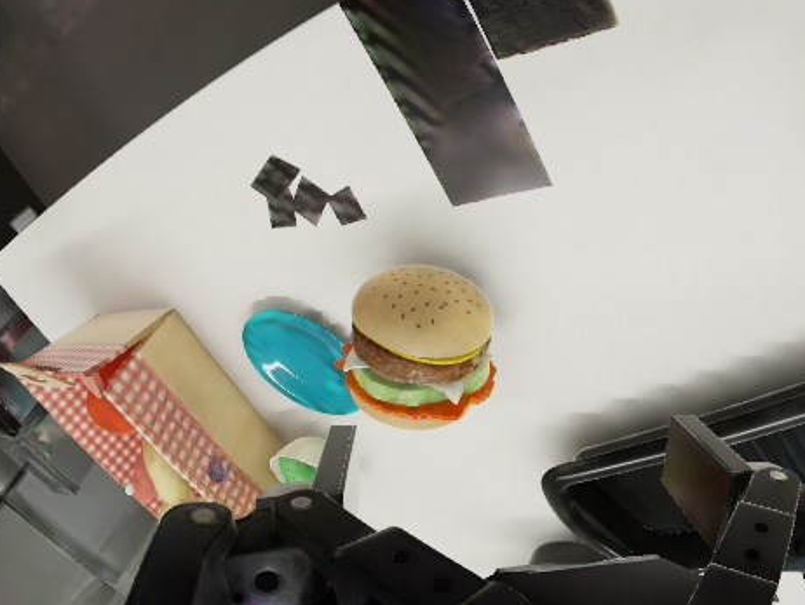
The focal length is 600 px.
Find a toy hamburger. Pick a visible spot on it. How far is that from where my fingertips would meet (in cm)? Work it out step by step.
Where the fingertips would meet: at (510, 437), depth ~ 16.8 cm
Toy hamburger: at (417, 340), depth ~ 25.8 cm
Forward = object depth - fingertip depth = 25.8 - 16.8 = 9.0 cm
Right of the fingertips ~ -2.5 cm
Down from the fingertips ~ -2.4 cm
Distance = sqrt(forward**2 + right**2 + down**2) = sqrt(9.0**2 + (-2.5)**2 + (-2.4)**2) = 9.6 cm
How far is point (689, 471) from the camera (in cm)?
14.0
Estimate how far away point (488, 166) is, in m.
0.25
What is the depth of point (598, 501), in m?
0.38
